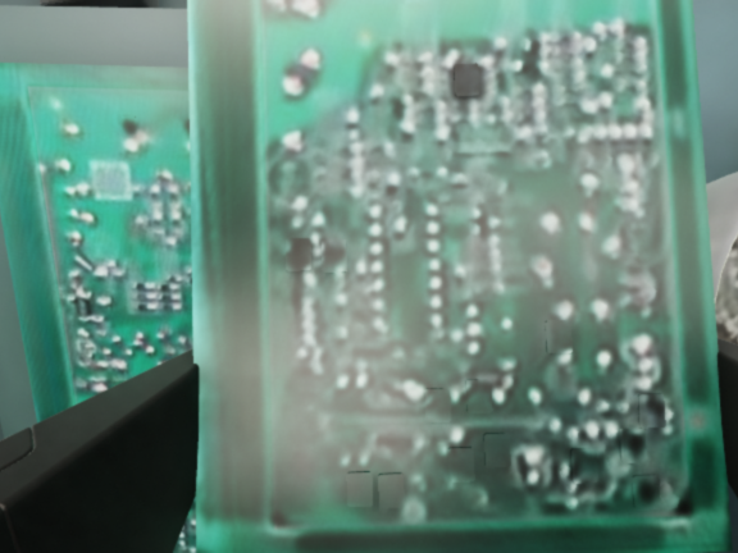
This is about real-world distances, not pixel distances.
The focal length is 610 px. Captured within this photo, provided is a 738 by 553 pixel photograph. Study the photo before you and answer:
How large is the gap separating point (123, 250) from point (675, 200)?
0.440ft

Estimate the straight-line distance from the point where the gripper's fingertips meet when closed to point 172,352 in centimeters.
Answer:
9.5

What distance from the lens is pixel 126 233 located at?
164 millimetres

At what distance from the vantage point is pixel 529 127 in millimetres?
98

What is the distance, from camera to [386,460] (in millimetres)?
95

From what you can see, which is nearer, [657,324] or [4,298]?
[657,324]

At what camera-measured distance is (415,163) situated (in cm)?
9.8

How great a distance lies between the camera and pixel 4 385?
20.8 cm

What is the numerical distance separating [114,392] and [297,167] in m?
0.043

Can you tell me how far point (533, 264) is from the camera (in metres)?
0.096

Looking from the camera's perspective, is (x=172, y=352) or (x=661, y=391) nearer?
(x=661, y=391)

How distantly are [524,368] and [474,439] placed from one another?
1.4 centimetres

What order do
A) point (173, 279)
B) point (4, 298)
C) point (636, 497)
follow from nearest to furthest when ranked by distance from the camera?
1. point (636, 497)
2. point (173, 279)
3. point (4, 298)

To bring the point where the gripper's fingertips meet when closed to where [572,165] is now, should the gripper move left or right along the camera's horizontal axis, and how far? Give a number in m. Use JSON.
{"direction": "right", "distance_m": 0.020}

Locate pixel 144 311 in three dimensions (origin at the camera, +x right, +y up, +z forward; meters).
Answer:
(-0.061, -0.010, 0.170)

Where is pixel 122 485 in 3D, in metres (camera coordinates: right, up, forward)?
(-0.030, -0.026, 0.076)

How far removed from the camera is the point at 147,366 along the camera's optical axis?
0.575 ft

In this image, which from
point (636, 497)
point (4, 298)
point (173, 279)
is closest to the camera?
point (636, 497)

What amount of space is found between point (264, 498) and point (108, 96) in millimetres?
109

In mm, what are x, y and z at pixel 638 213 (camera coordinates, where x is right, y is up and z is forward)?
(44, 10, 96)

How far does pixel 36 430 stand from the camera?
74 mm

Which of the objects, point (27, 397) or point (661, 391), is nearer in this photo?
point (661, 391)

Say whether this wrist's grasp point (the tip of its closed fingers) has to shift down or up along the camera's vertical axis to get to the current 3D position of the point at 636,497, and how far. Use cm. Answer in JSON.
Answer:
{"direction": "down", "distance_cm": 1.7}

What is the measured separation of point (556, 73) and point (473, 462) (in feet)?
0.210

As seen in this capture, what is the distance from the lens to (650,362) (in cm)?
9.4

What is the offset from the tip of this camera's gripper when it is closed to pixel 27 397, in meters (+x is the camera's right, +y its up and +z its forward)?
(-0.127, -0.023, 0.101)
